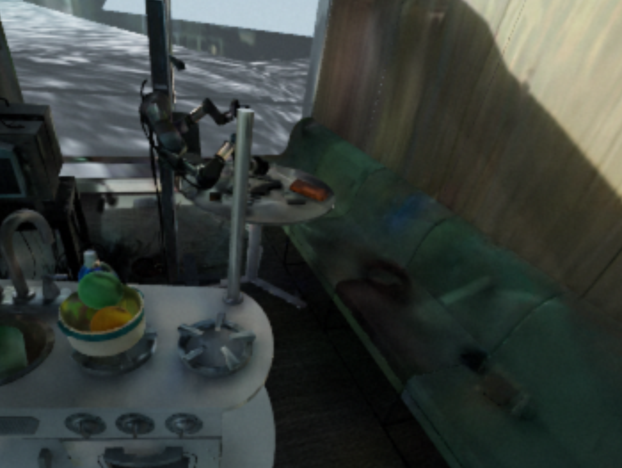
Input: Which lies at a shorter distance from the camera: the spot at pixel (55, 210) or the spot at pixel (102, 408)?
Output: The spot at pixel (102, 408).
Input: Tell me the depth offset from the white bowl at (82, 337) to the spot at pixel (201, 296).
Output: 247 millimetres.
Input: The spot at pixel (242, 180) vs the spot at pixel (201, 390), which is nearer the lens?
Output: The spot at pixel (201, 390).
